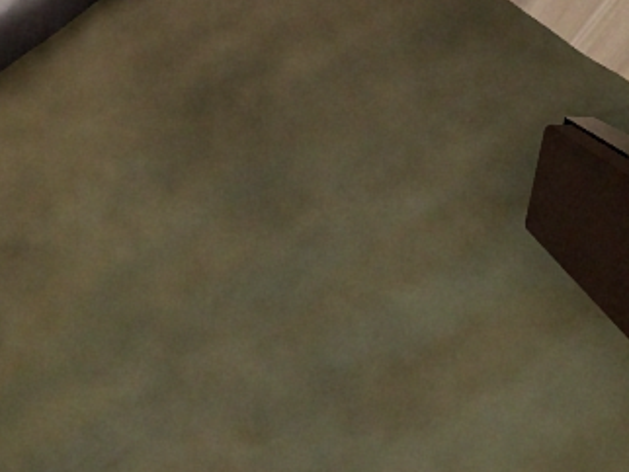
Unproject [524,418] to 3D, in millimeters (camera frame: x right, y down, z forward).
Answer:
(32, 27, 102)

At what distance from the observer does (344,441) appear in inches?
4.27

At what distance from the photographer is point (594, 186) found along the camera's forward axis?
2.84 inches

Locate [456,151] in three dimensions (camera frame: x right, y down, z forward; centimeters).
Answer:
(2.7, -1.7, 12.4)

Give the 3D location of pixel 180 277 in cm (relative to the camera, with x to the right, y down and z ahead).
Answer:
(-2.8, 0.8, 12.9)

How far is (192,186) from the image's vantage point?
13.8 centimetres

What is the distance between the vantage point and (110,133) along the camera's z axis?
15.2 cm

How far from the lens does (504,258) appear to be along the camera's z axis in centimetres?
11.3

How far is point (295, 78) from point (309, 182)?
0.028 meters

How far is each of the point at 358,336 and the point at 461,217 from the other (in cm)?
2.9

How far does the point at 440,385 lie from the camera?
0.107m

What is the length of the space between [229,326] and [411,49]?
2.86 inches

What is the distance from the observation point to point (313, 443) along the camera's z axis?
0.110 m

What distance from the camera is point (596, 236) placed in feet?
0.237

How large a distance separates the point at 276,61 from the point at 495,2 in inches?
1.98

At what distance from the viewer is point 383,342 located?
0.114m
